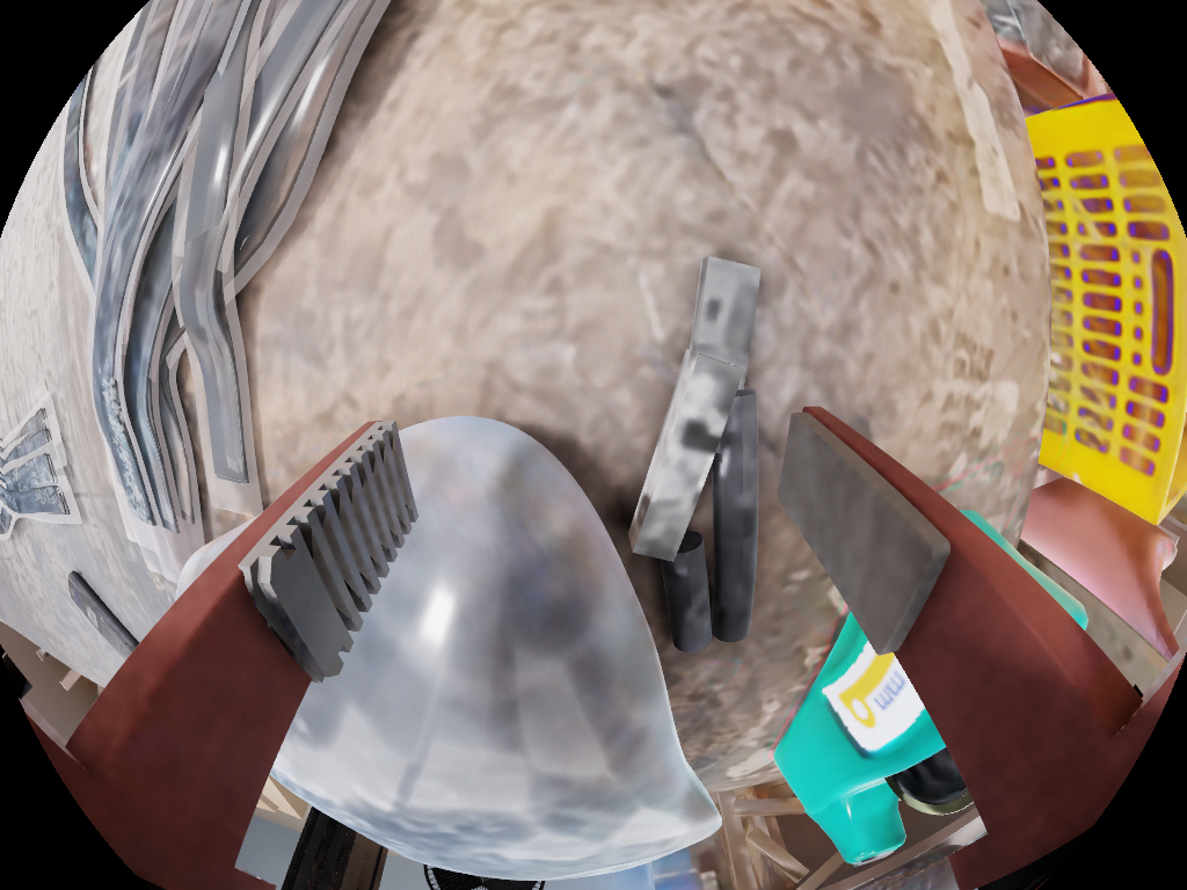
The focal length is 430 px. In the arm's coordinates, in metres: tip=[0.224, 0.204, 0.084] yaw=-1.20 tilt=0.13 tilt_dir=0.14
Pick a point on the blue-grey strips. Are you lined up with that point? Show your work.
Blue-grey strips: at (108, 415)
Spot straight below the gripper: (584, 381)
Gap right in the image: about -0.245 m
Gap up in the image: about 0.010 m, after correcting for the viewing angle (in raw pixels, the point is below the landing spot)
Image right, in the arm's axes = (cos(yaw), sin(yaw)) = (cos(-1.20), sin(-1.20)) = (0.362, -0.932)
Image up, in the arm's axes = (-sin(yaw), cos(yaw)) = (0.932, 0.362)
Move = gap right * image right + gap up * image up = -0.245 * (0.362, -0.932) + 0.010 * (0.932, 0.362) = (-0.079, 0.232) m
Target = tip + move = (0.224, 0.204) + (-0.079, 0.232) = (0.145, 0.436) m
Length of the move = sqrt((-0.079)^2 + 0.232^2) = 0.245 m
Lined up (within 0.02 m)? 0.245 >= 0.02, so no
